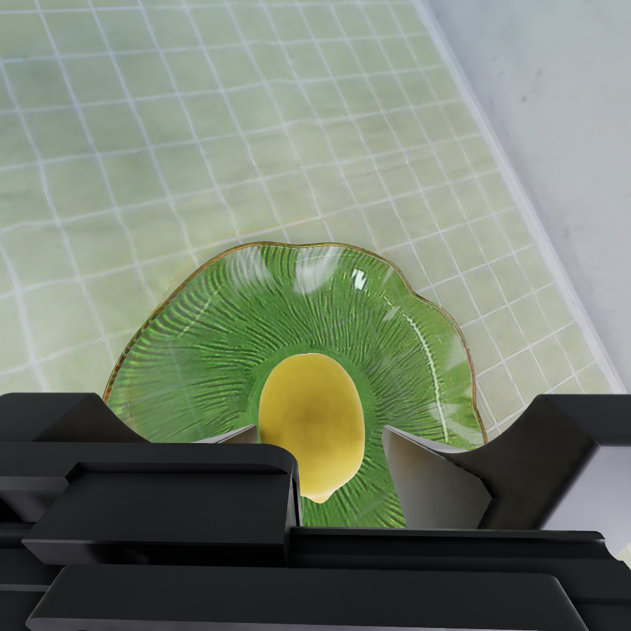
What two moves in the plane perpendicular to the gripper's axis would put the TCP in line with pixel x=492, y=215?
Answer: Right: 17.4cm / up: 10.7cm
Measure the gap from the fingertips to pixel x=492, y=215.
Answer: 26.9cm
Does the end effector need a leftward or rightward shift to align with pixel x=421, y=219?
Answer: Right
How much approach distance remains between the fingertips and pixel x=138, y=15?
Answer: 19.1cm
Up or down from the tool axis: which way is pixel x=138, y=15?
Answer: Up
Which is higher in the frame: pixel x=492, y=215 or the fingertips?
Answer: Pixel x=492, y=215
